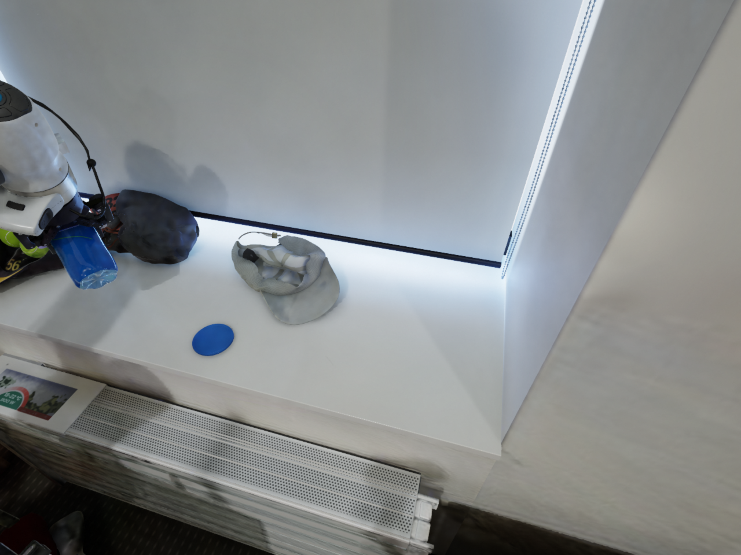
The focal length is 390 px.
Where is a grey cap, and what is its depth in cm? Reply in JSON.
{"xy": [289, 274], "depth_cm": 91.0}
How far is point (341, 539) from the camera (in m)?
0.783
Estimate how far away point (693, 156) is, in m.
0.293
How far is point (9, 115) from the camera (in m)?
0.462
